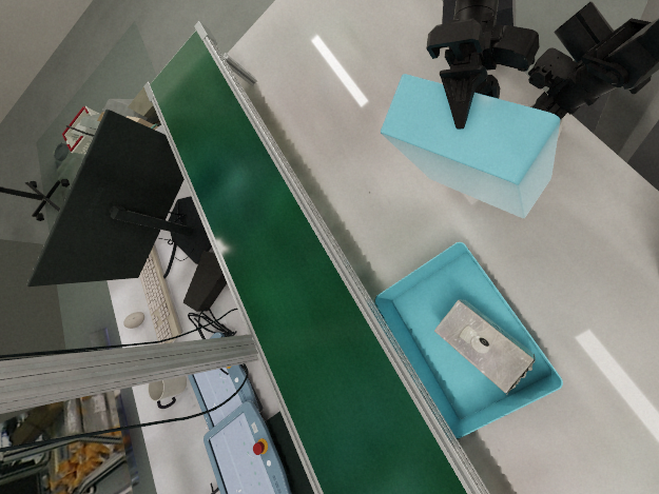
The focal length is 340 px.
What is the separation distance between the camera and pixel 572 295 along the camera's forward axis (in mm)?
665

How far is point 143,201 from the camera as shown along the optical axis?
3.963 ft

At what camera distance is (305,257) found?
792 millimetres

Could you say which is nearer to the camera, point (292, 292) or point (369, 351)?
point (369, 351)

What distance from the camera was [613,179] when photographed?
64.9cm

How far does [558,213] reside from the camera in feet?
2.272

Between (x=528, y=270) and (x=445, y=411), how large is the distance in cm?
34.6

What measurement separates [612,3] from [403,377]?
1.814 meters

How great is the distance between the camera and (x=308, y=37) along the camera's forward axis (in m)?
1.126

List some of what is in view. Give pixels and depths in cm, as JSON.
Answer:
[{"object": "teach pendant", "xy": [236, 449], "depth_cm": 106.2}, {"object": "empty blue tray", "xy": [512, 155], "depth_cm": 41.6}, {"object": "grey box", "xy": [476, 330], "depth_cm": 66.4}, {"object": "monitor", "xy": [110, 239], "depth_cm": 118.1}]

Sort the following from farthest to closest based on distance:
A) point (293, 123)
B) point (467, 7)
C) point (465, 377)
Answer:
point (293, 123) → point (465, 377) → point (467, 7)

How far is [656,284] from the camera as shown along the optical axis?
59.8 centimetres

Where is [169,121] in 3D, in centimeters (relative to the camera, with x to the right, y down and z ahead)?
(-51.7, -41.4, 113.6)

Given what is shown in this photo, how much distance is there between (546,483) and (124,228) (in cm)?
133.1

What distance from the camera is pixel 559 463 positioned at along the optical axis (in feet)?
2.123

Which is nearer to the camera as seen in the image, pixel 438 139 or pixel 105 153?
pixel 438 139

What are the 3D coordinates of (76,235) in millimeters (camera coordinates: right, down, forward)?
(-755, -41, 1095)

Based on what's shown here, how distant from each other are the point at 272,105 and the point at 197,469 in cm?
124.4
